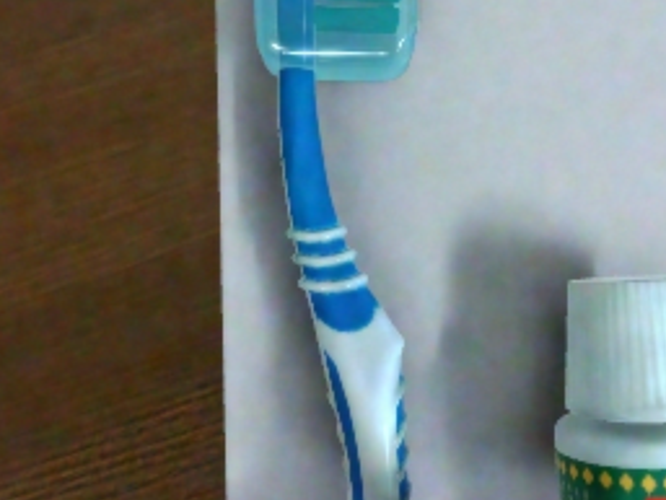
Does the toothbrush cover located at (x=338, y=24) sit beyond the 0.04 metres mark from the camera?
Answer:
Yes.
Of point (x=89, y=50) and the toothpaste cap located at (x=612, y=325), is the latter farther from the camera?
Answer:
No.
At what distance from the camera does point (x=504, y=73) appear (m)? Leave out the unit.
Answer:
0.11
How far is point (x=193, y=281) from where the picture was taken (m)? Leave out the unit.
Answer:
0.20
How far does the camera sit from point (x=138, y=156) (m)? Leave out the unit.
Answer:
0.20
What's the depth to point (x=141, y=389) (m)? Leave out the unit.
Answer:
0.20
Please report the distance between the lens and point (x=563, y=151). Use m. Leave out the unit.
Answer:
0.11
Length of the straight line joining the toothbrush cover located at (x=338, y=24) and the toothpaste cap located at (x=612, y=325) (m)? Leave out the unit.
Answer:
0.05
